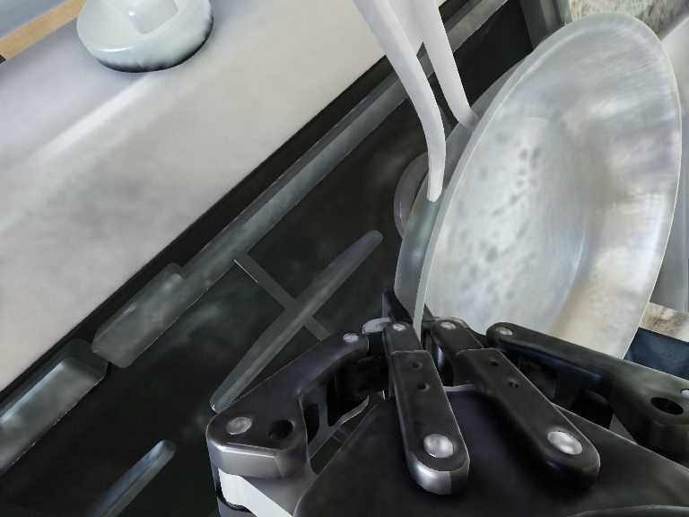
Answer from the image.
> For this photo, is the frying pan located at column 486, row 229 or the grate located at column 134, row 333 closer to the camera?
The grate is closer.
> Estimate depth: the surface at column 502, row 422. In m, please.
It's roughly 0.08 metres from the lens.
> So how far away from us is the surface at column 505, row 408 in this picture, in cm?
Maybe 8 centimetres.
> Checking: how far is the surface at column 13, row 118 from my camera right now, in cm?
About 14 centimetres from the camera.
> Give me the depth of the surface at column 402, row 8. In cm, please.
It's about 8 centimetres away.
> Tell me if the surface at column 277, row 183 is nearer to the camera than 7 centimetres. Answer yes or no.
No.
